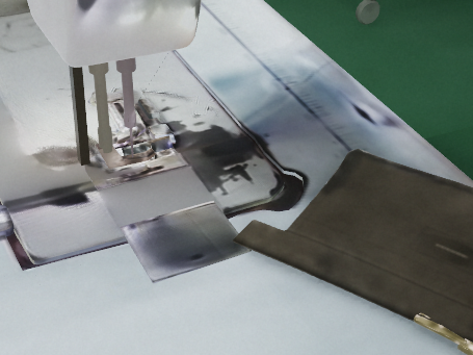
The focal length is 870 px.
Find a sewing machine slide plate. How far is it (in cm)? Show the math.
Position in the image: (171, 238)
Endpoints: (136, 255), (231, 224)
Size in pixels = sqrt((231 - 136)^2 + (255 - 224)^2) = 100 px
Actual size: about 6.4 cm
Distance from the camera = focal length * actual size / size in pixels = 870 * 6.4 / 100 = 55.7 cm
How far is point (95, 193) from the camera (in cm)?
56.5
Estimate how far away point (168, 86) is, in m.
0.670
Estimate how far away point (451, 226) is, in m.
0.532
